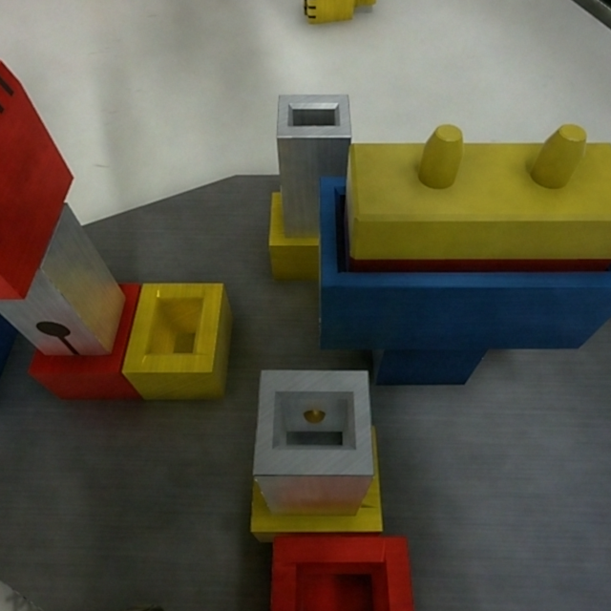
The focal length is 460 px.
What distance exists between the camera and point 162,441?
152 millimetres

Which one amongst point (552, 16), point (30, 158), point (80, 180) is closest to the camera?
point (30, 158)

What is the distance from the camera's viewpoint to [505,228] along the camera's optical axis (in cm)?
9.4

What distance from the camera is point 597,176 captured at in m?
0.10

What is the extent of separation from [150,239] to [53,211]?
8.6cm

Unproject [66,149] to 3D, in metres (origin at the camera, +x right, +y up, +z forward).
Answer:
(-0.132, 0.086, 0.258)

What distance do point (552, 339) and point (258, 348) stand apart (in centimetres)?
9.7

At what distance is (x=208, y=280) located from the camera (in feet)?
0.62

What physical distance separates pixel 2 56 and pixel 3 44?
0.053 ft

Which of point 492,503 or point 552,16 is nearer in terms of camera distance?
point 492,503

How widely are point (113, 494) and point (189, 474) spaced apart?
0.02 m

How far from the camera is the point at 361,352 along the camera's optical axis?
16.9 centimetres

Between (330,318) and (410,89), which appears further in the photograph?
(410,89)

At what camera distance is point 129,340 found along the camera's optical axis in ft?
0.50

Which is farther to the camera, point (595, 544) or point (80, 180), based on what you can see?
point (80, 180)

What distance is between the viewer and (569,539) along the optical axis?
134 millimetres

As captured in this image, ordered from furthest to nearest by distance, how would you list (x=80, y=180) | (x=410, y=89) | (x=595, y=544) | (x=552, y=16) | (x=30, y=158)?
(x=552, y=16) → (x=410, y=89) → (x=80, y=180) → (x=595, y=544) → (x=30, y=158)

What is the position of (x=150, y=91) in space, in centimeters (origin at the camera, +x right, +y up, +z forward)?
(-9.5, 13.2, 28.8)

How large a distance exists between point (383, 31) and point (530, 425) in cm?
28.9

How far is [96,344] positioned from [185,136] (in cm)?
16.4

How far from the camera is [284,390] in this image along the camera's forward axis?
91mm

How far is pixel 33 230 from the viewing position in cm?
10.8

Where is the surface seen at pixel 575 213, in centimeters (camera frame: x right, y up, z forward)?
(5.4, 1.8, 9.2)
